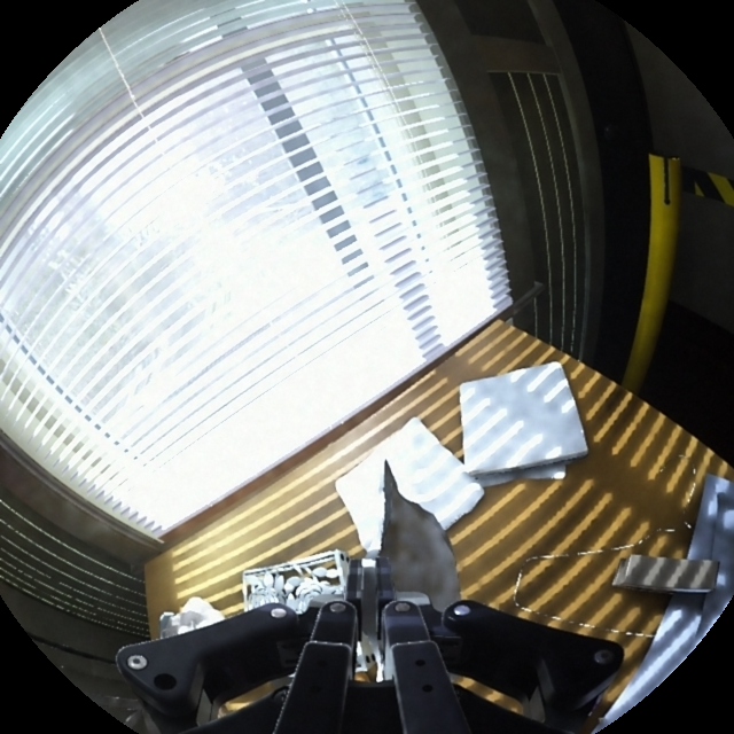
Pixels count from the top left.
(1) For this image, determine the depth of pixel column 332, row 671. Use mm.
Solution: 42
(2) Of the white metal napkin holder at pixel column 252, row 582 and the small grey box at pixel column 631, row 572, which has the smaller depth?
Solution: small grey box
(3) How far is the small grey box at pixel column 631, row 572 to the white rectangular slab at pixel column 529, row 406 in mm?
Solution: 255
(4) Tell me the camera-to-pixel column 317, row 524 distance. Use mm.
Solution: 382
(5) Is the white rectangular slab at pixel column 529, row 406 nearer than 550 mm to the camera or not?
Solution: yes
